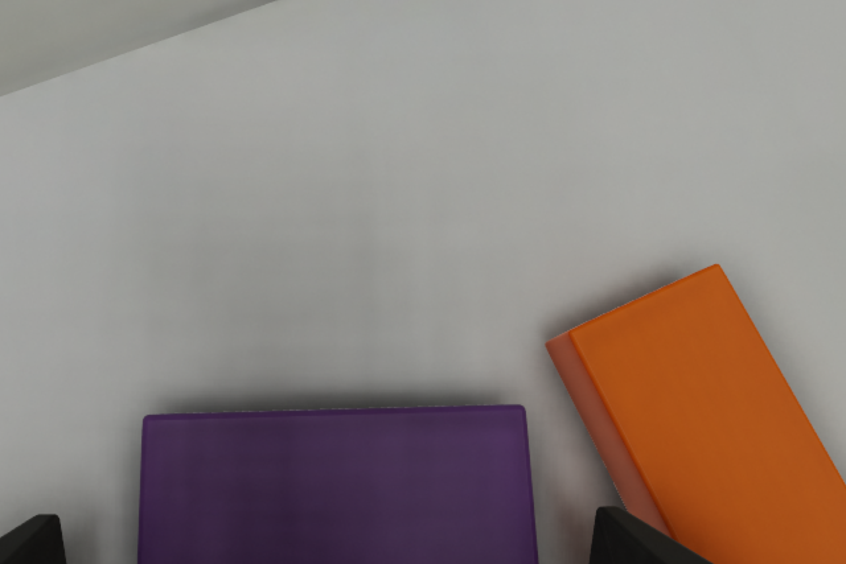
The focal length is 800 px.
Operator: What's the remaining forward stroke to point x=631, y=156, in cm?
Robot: 5.4 centimetres
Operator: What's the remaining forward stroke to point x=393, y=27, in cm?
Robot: 6.9 centimetres
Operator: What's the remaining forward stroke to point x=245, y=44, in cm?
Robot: 6.7 centimetres
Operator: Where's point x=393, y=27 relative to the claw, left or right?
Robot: right
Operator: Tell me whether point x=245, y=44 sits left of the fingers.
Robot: yes
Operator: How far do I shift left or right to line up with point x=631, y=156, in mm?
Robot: right 56 millimetres
